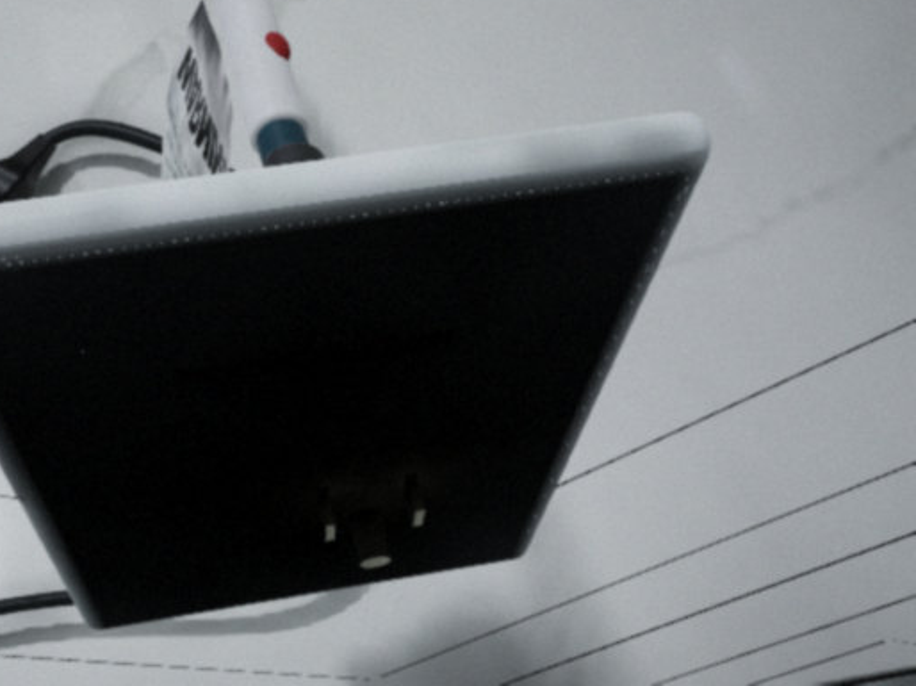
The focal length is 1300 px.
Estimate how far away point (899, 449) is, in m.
0.44
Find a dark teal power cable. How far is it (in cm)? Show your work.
Location: (269, 56)
Edges: (232, 70), (290, 55)
Size in the image = √((290 - 232)² + (70 - 55)²) = 60 px
True size ≈ 1.1 cm
Distance = focal length · true size / size in the image = 1300 · 1.1 / 60 = 23.8 cm
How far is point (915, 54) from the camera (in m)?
0.52
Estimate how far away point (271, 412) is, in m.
0.15
